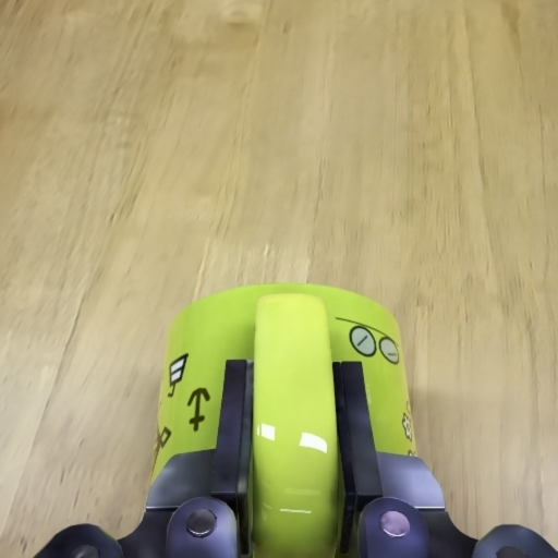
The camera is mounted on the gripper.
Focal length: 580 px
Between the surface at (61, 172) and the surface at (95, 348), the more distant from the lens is the surface at (61, 172).
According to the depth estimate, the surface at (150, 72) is 33.6 cm from the camera.
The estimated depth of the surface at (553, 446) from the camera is 23.2 cm.
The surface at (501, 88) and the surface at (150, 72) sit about 19.8 cm from each other.
